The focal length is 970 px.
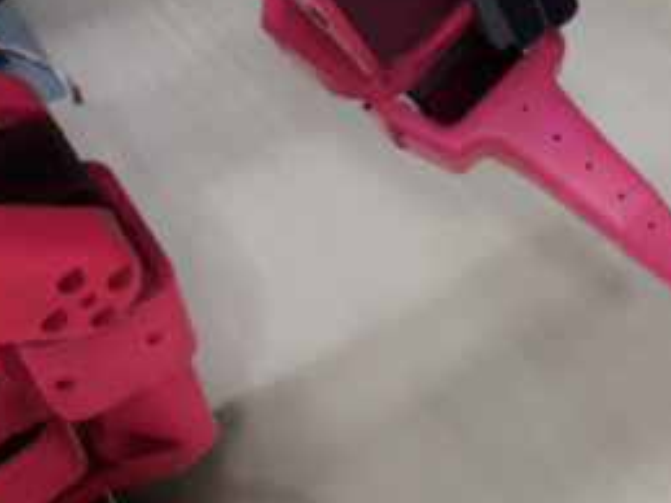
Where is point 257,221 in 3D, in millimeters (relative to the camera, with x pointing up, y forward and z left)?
(12, 380, 28)

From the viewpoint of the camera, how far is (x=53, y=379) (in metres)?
0.229

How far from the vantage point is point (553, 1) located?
0.651 ft

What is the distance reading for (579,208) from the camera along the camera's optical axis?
0.714 feet

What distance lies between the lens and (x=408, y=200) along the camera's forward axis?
0.378 m

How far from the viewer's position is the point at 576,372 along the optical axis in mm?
320

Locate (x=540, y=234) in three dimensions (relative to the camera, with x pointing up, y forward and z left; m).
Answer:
(0.006, 0.359, -0.077)

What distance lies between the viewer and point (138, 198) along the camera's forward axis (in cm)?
39.6

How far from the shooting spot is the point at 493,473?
11.91 inches

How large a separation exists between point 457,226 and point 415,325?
47mm

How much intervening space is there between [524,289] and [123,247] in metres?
0.178

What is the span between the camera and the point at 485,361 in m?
0.328

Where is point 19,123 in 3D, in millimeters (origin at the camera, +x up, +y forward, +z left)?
(29, 228, 69)

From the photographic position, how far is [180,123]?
0.421 m

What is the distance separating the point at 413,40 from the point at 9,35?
322mm
